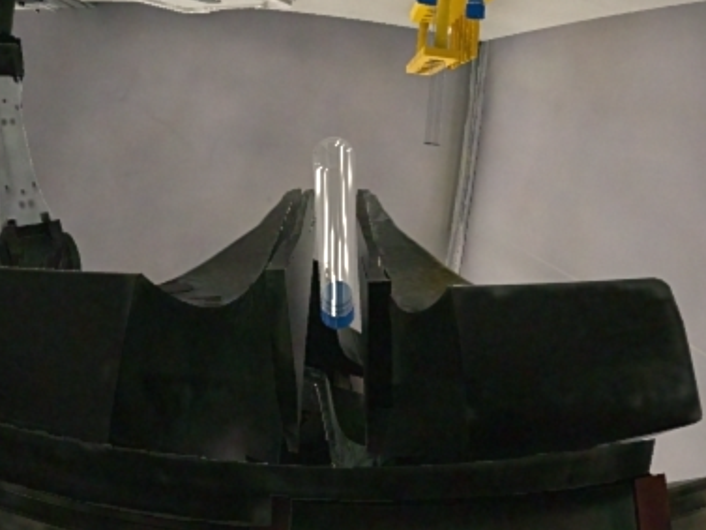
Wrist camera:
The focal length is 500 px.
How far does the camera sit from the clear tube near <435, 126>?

531 millimetres

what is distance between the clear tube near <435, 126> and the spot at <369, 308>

493 millimetres

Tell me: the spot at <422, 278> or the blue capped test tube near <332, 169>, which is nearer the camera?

the spot at <422, 278>

